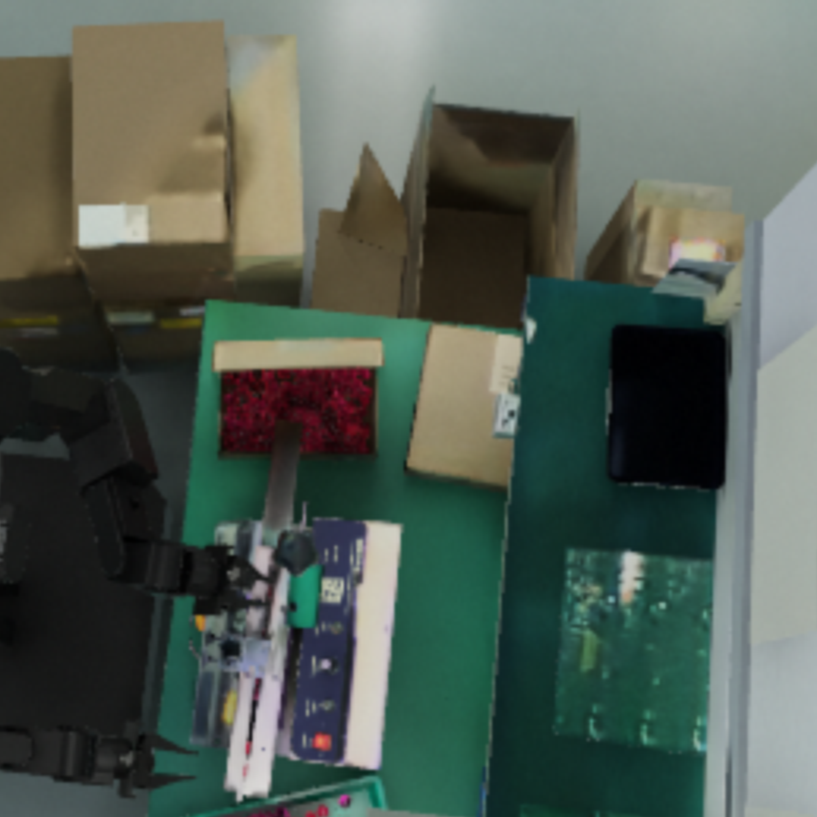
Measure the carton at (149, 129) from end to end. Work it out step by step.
Actual size ≈ 50.1 cm
Edge pixels: (146, 22), (155, 299)
Apparent size = √((155 − 146)² + (299 − 22)²) = 277 px
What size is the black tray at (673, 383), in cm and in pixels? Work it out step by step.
Actual size ≈ 23.0 cm
Edge pixels: (665, 328), (665, 485)
Apparent size = 485 − 328 = 157 px
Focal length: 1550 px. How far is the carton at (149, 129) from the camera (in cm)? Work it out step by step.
Distance = focal length × actual size / apparent size = 1550 × 50.1 / 277 = 280.3 cm
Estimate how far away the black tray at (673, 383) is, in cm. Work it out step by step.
Distance = focal length × actual size / apparent size = 1550 × 23.0 / 157 = 227.1 cm
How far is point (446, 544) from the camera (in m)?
2.54
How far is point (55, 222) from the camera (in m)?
2.73
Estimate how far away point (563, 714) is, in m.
2.18
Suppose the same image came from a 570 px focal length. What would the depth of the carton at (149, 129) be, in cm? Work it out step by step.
Distance = focal length × actual size / apparent size = 570 × 50.1 / 277 = 103.1 cm
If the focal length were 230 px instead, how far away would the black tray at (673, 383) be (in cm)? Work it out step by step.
Distance = focal length × actual size / apparent size = 230 × 23.0 / 157 = 33.7 cm
